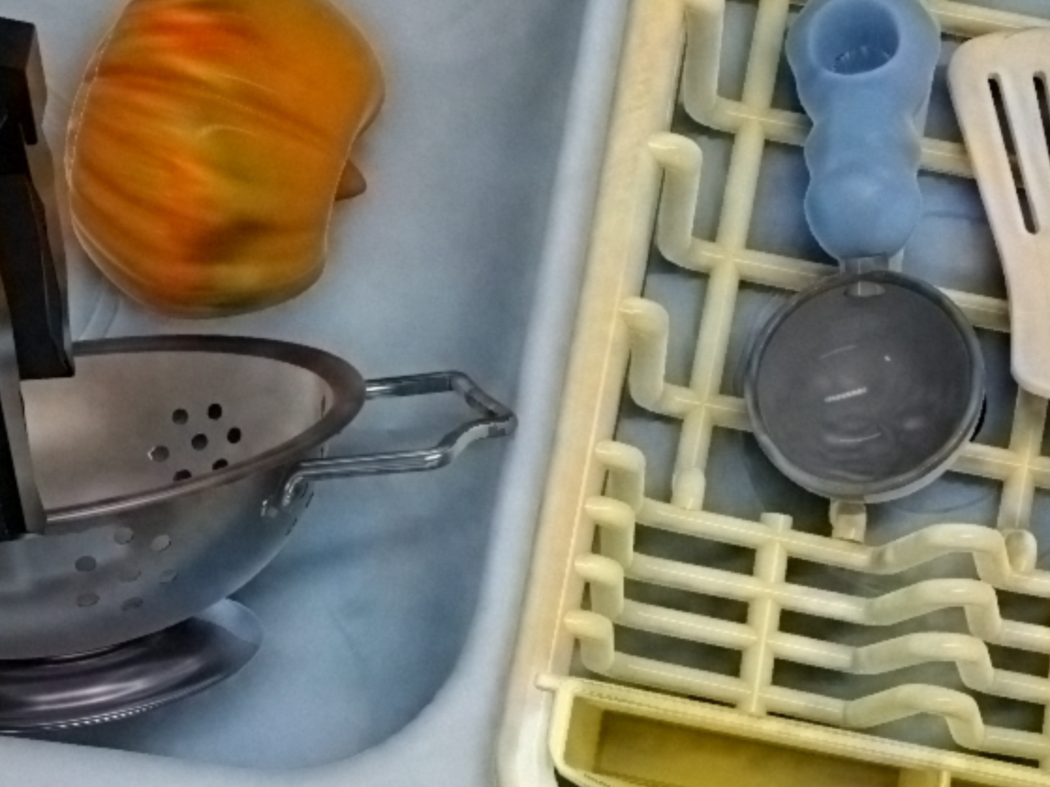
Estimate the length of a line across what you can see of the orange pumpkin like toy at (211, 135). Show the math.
True size: about 4.8 cm
Edge pixels: (85, 71), (339, 200)
Size in the image = sqrt((339 - 85)^2 + (200 - 71)^2) = 285 px
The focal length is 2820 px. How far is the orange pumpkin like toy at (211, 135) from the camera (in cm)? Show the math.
Distance from the camera = focal length * true size / size in the image = 2820 * 4.8 / 285 = 47.5 cm
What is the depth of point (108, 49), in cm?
46.3
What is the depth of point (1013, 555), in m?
0.45
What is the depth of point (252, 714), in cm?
46.4
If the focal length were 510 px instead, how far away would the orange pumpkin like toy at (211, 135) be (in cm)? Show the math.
Distance from the camera = focal length * true size / size in the image = 510 * 4.8 / 285 = 8.6 cm
